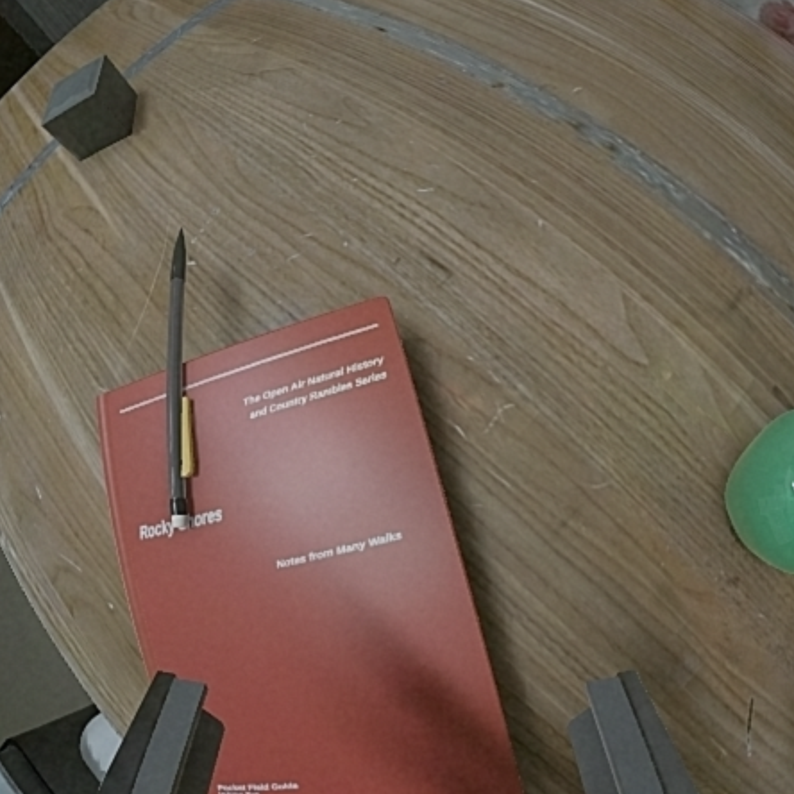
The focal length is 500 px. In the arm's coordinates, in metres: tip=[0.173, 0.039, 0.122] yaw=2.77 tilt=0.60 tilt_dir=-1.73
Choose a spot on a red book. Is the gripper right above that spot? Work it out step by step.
Red book: pixel (396, 741)
Where the gripper would land: (424, 603)
Error right in the picture ≈ -0.012 m
Error up in the picture ≈ -0.061 m
Picture right, in the arm's axes = (cos(yaw), sin(yaw)) = (cos(2.77), sin(2.77)) = (-0.932, 0.363)
Picture up, in the arm's axes = (-sin(yaw), cos(yaw)) = (-0.363, -0.932)
Move = error right * picture right + error up * picture up = -0.012 * (-0.932, 0.363) + (-0.061) * (-0.363, -0.932) = (0.033, 0.052) m
Target = tip + move = (0.173, 0.039) + (0.033, 0.052) = (0.206, 0.091) m
Distance to move = sqrt(0.033^2 + 0.052^2) = 0.062 m
Lined up (within 0.02 m)? 0.062 >= 0.02, so no
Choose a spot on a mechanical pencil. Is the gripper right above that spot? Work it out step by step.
Mechanical pencil: pixel (181, 453)
Where the gripper would land: (424, 603)
Error right in the picture ≈ -0.106 m
Error up in the picture ≈ 0.061 m
Picture right, in the arm's axes = (cos(yaw), sin(yaw)) = (cos(2.77), sin(2.77)) = (-0.932, 0.363)
Picture up, in the arm's axes = (-sin(yaw), cos(yaw)) = (-0.363, -0.932)
Move = error right * picture right + error up * picture up = -0.106 * (-0.932, 0.363) + 0.061 * (-0.363, -0.932) = (0.077, -0.095) m
Target = tip + move = (0.173, 0.039) + (0.077, -0.095) = (0.250, -0.056) m
Distance to move = sqrt(0.077^2 + (-0.095)^2) = 0.122 m
Lined up (within 0.02 m)? 0.122 >= 0.02, so no
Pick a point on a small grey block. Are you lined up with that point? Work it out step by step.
Small grey block: pixel (81, 111)
Where the gripper would land: (424, 603)
Error right in the picture ≈ -0.244 m
Error up in the picture ≈ 0.310 m
Picture right, in the arm's axes = (cos(yaw), sin(yaw)) = (cos(2.77), sin(2.77)) = (-0.932, 0.363)
Picture up, in the arm's axes = (-sin(yaw), cos(yaw)) = (-0.363, -0.932)
Move = error right * picture right + error up * picture up = -0.244 * (-0.932, 0.363) + 0.310 * (-0.363, -0.932) = (0.115, -0.377) m
Target = tip + move = (0.173, 0.039) + (0.115, -0.377) = (0.288, -0.338) m
Distance to move = sqrt(0.115^2 + (-0.377)^2) = 0.394 m
Lined up (within 0.02 m)? 0.394 >= 0.02, so no
